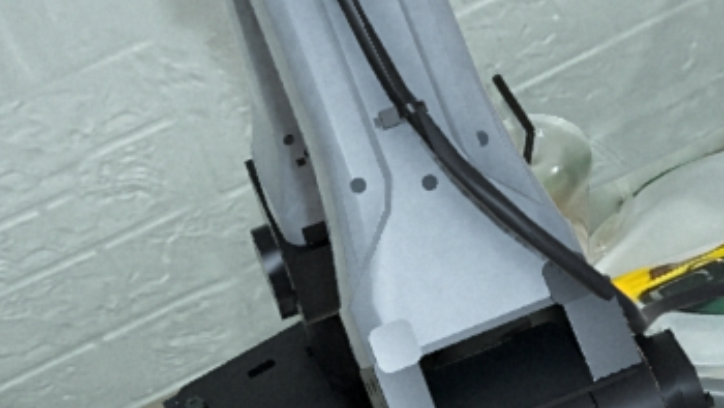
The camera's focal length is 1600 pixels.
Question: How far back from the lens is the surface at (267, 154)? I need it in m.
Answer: around 0.645 m

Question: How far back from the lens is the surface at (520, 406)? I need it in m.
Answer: around 0.401 m

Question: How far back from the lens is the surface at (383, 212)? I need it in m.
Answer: around 0.405 m

